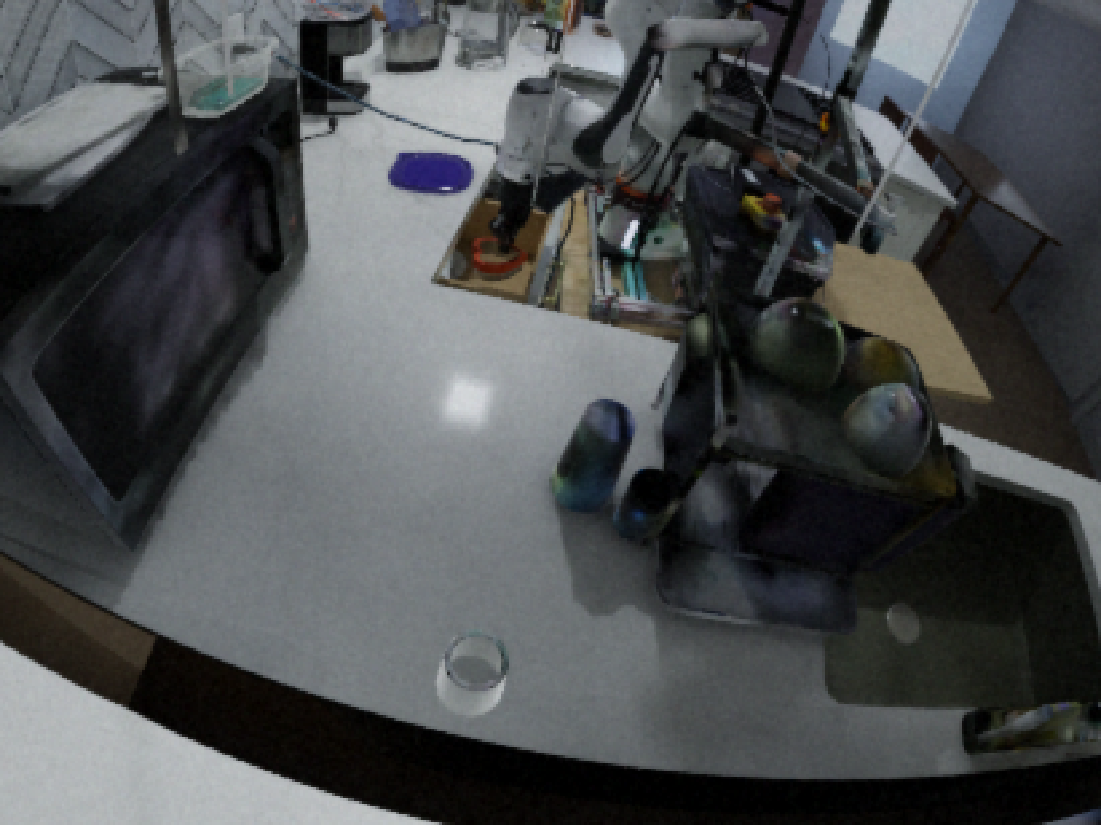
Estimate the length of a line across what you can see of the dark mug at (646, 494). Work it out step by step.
Actual span: about 9.2 cm
Edge pixels: (620, 535), (662, 471)
Span in the image = sqrt((662 - 620)^2 + (535 - 471)^2) = 77 px
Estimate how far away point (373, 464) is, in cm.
69.9
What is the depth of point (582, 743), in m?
0.53
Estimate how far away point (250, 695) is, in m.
1.26
